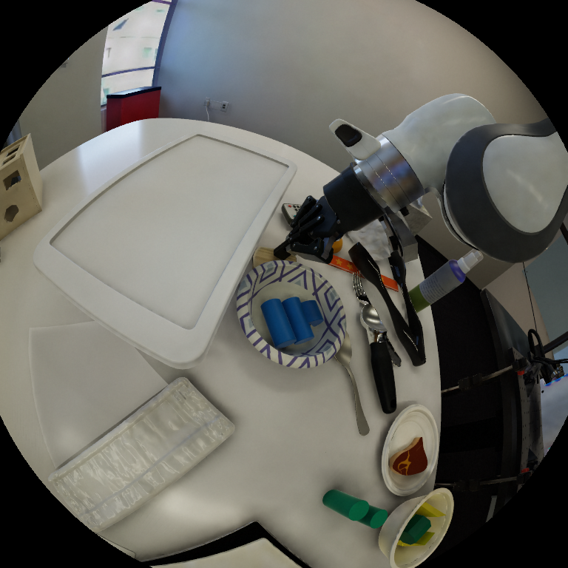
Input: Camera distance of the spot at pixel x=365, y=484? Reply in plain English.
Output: The camera sees the spot at pixel x=365, y=484 at a depth of 19.4 centimetres.
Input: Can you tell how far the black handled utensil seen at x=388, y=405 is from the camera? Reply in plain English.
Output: The camera sees the black handled utensil seen at x=388, y=405 at a depth of 25.4 centimetres.
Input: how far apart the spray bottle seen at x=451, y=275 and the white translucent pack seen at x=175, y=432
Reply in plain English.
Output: The estimated distance from the white translucent pack seen at x=175, y=432 to the spray bottle seen at x=451, y=275 is 47.2 centimetres.
